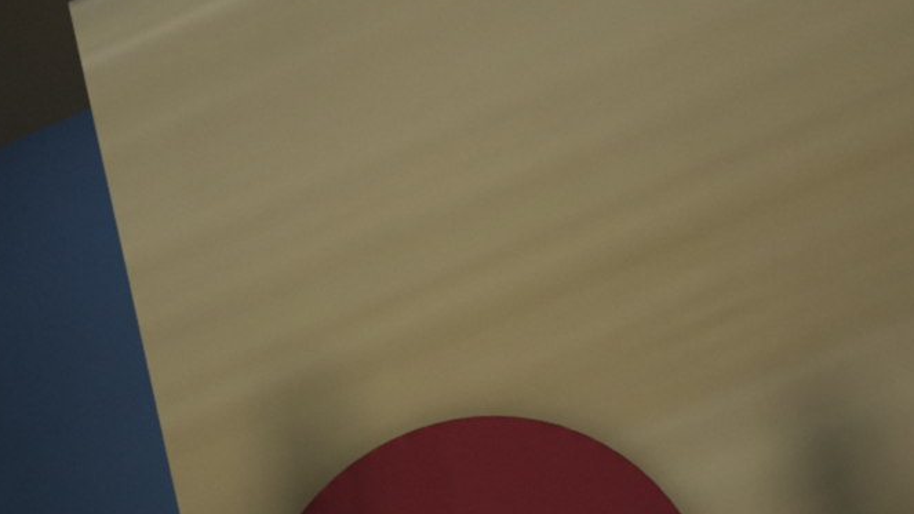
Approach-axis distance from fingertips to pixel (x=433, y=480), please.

3.1 inches along the approach axis.

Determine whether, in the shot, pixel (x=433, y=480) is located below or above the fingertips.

In the shot, pixel (x=433, y=480) is below the fingertips.

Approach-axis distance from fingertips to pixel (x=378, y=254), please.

5.0 inches along the approach axis.

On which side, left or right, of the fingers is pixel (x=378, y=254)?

Left for pixel (x=378, y=254).

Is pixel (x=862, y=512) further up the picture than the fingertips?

Nope.

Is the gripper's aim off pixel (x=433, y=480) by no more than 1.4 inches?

nope

